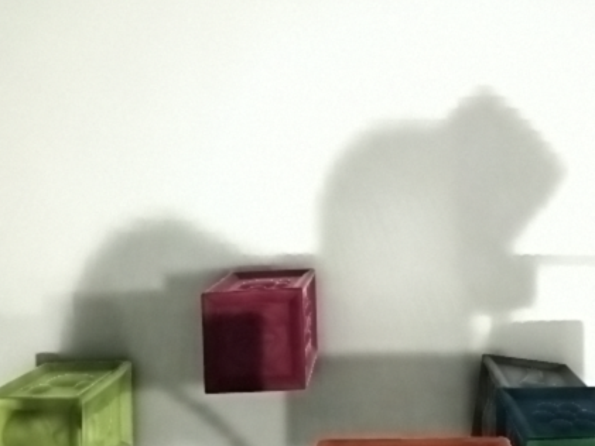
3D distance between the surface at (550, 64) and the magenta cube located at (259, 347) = 240 mm
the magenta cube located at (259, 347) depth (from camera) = 284 mm
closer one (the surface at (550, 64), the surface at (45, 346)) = The surface at (550, 64)
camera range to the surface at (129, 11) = 335 mm
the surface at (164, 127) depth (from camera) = 337 mm
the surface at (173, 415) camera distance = 351 mm
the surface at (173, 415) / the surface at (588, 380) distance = 262 mm
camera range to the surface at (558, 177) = 293 mm
